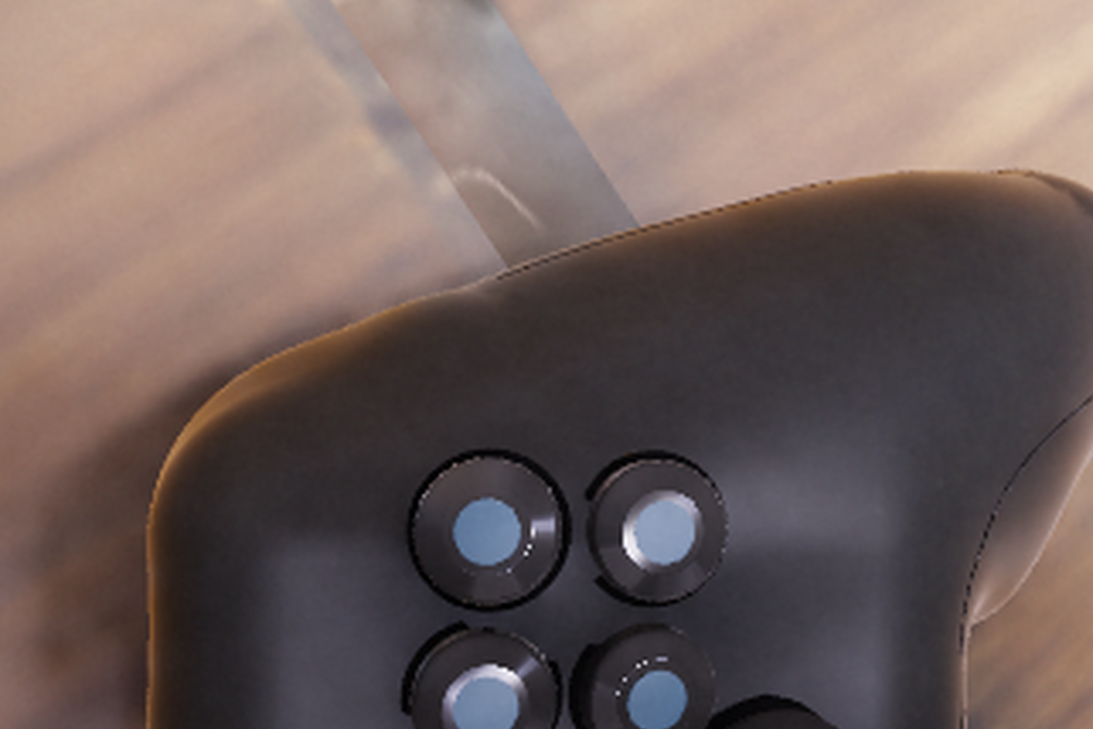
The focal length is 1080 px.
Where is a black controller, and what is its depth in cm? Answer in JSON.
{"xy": [577, 597], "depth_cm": 7.7}
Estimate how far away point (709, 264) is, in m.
0.089
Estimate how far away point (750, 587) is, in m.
0.081
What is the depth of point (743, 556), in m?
0.081
